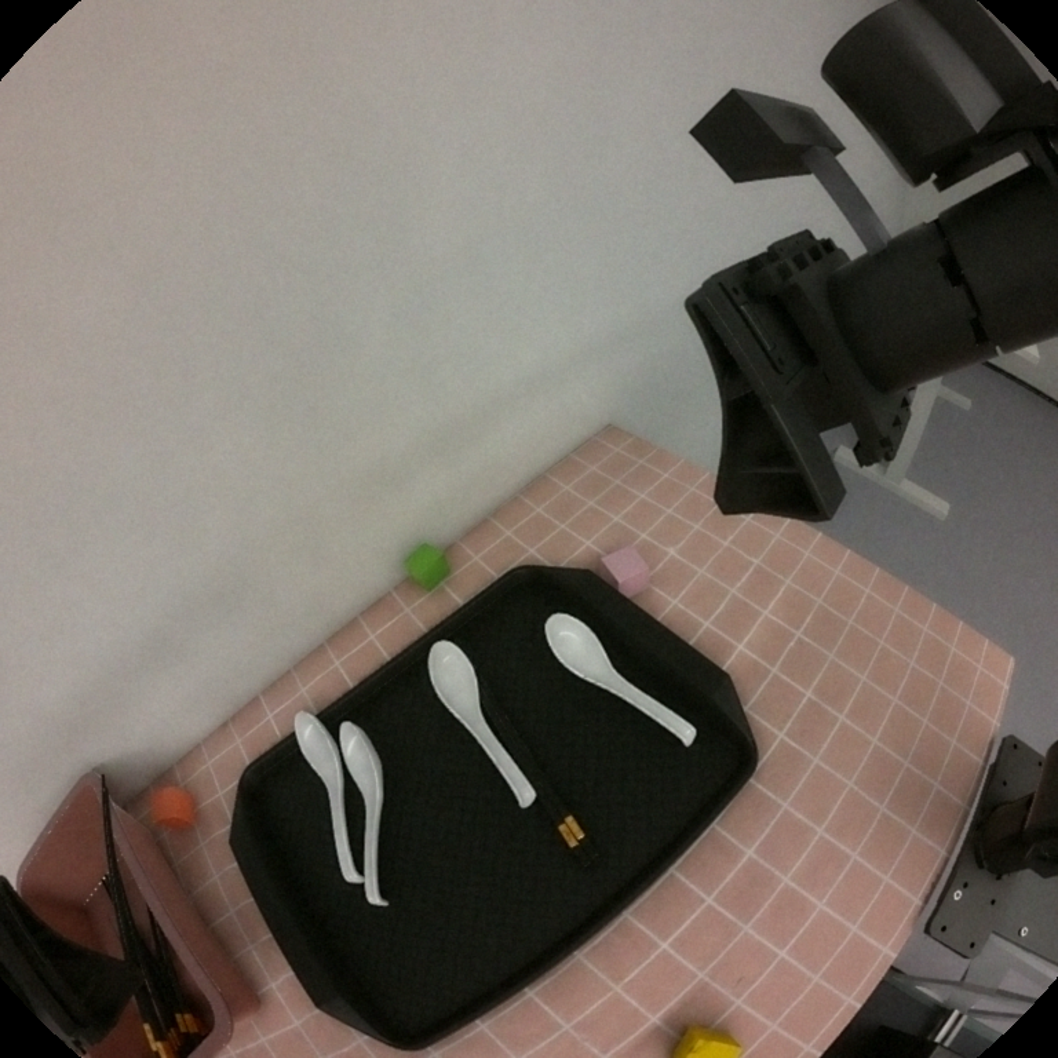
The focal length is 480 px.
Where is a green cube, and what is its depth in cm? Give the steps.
Pixel: (424, 568)
Edges: (413, 552), (442, 581)
Apparent span = sqrt((442 - 413)^2 + (581 - 552)^2) = 41 px
Physical span: about 4.3 cm
Distance from the camera = focal length * physical span / apparent span = 480 * 4.3 / 41 = 50.3 cm
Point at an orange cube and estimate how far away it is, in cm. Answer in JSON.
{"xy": [164, 813], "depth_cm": 31.1}
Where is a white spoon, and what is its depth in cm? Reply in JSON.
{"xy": [306, 725], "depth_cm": 38.1}
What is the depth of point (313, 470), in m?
0.379
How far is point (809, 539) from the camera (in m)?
0.462
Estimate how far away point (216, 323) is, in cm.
26.3
